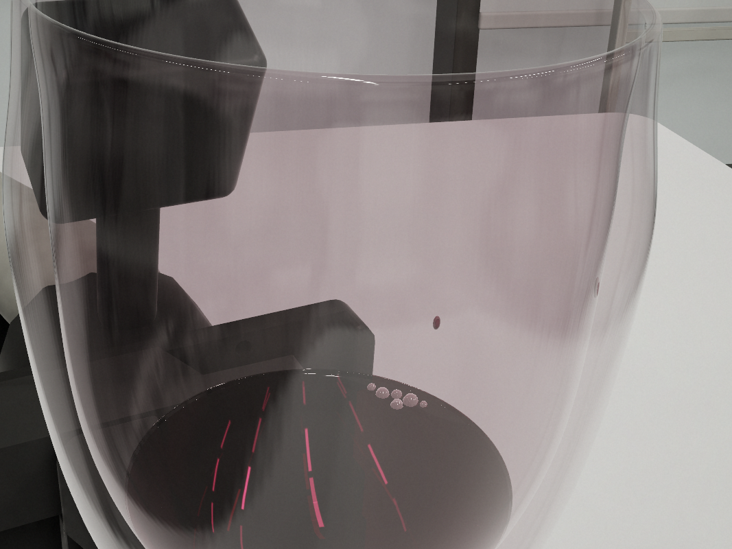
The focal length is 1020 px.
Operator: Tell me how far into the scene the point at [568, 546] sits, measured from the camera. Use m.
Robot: I'd say 0.42 m.
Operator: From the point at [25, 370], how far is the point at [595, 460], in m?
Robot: Around 0.32 m.
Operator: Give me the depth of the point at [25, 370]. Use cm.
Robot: 22 cm or so.
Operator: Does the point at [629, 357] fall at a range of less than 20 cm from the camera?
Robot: no
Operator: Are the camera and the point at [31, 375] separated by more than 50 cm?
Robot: no
